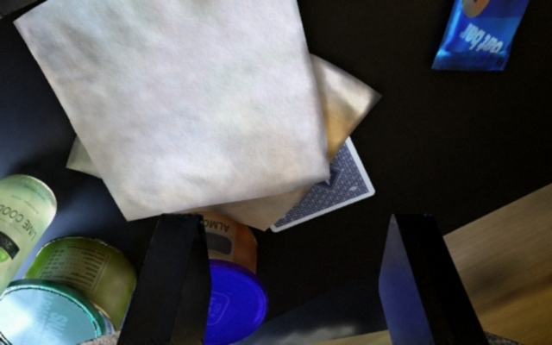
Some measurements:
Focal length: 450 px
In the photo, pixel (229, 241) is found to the left of the gripper.
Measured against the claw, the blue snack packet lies right.
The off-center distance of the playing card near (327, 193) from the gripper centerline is 4 centimeters right.
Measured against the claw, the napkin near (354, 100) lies right.
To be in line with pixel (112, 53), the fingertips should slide 11 centimeters left.
